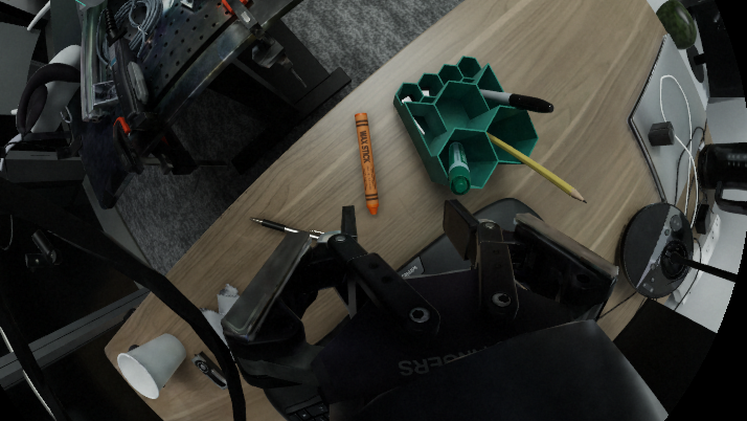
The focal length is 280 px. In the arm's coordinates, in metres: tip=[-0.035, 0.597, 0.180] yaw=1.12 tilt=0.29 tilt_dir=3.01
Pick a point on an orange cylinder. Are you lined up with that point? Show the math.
Orange cylinder: at (362, 119)
Spot straight below the gripper: (387, 191)
Error right in the image ≈ -0.024 m
Error up in the image ≈ 0.083 m
Image right, in the arm's axes = (cos(yaw), sin(yaw)) = (cos(1.12), sin(1.12)) = (0.436, 0.900)
Image up, in the arm's axes = (-sin(yaw), cos(yaw)) = (-0.900, 0.436)
Move = error right × image right + error up × image up = -0.024 × (0.436, 0.900) + 0.083 × (-0.900, 0.436) = (-0.085, 0.015) m
Goal = tip + move = (-0.035, 0.597) + (-0.085, 0.015) = (-0.120, 0.612) m
Distance to move = √((-0.085)² + 0.015²) = 0.086 m
Lined up (within 0.02 m)? 0.086 ≥ 0.02, so no
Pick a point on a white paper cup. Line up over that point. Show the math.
White paper cup: at (146, 359)
Spot straight below the gripper: (387, 191)
Error right in the image ≈ -0.351 m
Error up in the image ≈ -0.243 m
Image right, in the arm's axes = (cos(yaw), sin(yaw)) = (cos(1.12), sin(1.12)) = (0.436, 0.900)
Image up, in the arm's axes = (-sin(yaw), cos(yaw)) = (-0.900, 0.436)
Move = error right × image right + error up × image up = -0.351 × (0.436, 0.900) + (-0.243) × (-0.900, 0.436) = (0.066, -0.422) m
Goal = tip + move = (-0.035, 0.597) + (0.066, -0.422) = (0.031, 0.175) m
Distance to move = √(0.066² + (-0.422)²) = 0.427 m
Already lined up (within 0.02 m)? 0.427 ≥ 0.02, so no
